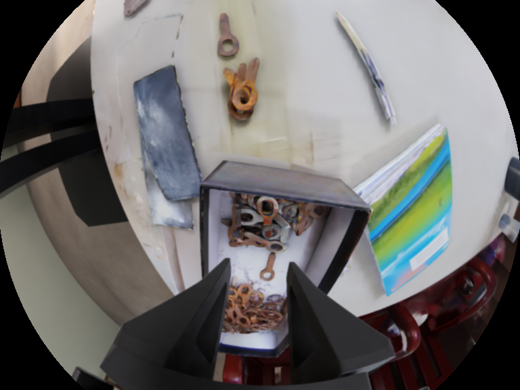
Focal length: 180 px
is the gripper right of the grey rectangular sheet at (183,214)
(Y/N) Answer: Y
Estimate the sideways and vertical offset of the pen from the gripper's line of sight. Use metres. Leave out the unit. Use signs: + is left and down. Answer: (-0.115, -0.133)
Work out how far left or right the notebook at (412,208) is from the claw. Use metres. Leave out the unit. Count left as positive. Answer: -0.184
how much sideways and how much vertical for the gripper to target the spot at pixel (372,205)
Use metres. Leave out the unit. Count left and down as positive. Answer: (-0.105, -0.015)
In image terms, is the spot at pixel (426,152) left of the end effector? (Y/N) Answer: N
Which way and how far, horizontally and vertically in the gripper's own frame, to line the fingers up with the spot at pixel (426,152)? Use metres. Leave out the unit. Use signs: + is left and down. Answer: (-0.184, -0.073)
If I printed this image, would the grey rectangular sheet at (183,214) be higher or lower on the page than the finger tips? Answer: higher
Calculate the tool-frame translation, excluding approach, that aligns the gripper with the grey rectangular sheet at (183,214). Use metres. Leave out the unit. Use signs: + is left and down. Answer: (0.090, 0.014)
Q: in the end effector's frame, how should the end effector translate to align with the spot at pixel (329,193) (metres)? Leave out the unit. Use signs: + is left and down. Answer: (-0.051, -0.034)
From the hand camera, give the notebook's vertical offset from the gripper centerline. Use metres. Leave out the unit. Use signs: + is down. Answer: -0.003
